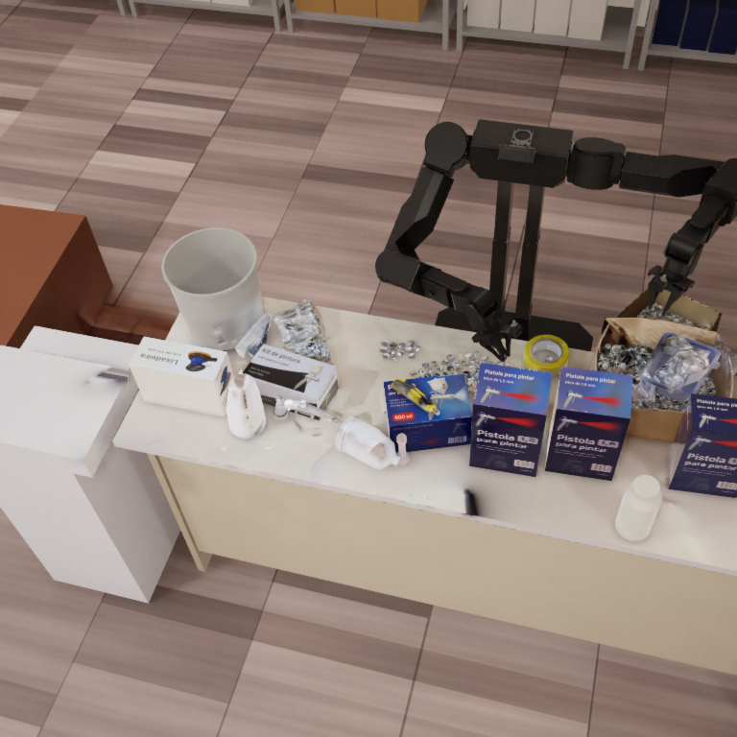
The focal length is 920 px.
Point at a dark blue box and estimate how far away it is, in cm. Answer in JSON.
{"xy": [520, 414], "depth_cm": 215.3}
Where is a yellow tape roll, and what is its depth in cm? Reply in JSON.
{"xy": [533, 360], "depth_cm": 253.5}
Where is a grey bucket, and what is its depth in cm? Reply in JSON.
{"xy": [194, 268], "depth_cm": 269.8}
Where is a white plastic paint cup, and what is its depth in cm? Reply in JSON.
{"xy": [365, 449], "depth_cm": 234.2}
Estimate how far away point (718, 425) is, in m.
2.099
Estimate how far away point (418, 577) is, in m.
2.887
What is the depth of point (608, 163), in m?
2.434
